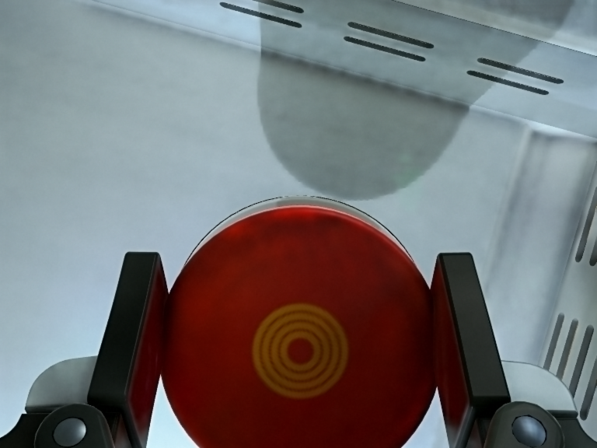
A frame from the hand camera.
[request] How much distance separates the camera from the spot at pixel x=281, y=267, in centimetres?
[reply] 14.1
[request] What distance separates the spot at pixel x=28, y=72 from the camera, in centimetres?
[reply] 25.9
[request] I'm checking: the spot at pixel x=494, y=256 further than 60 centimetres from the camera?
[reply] no
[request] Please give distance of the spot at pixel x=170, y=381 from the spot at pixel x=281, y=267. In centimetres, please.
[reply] 3.5
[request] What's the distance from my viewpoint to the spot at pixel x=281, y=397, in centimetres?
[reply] 14.2
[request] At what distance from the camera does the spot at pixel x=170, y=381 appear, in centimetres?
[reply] 14.2
